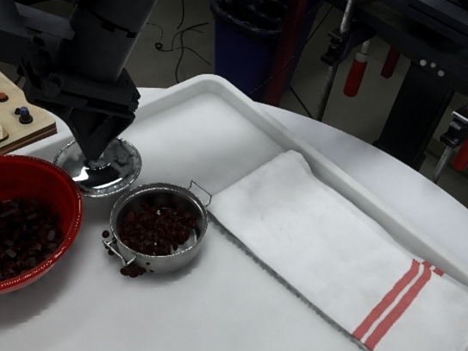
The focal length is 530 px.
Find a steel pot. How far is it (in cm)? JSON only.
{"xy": [156, 191], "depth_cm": 57.2}
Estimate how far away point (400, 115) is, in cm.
81.3
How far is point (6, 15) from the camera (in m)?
0.393
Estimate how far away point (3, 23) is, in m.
0.381
